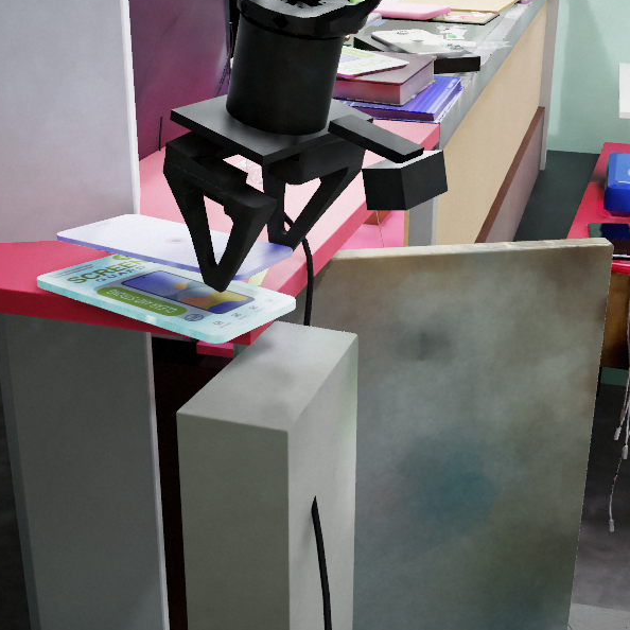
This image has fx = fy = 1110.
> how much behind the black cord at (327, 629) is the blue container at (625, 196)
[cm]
152.0 cm
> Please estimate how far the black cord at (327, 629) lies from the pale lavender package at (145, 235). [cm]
26.8 cm
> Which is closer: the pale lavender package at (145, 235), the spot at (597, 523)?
The pale lavender package at (145, 235)
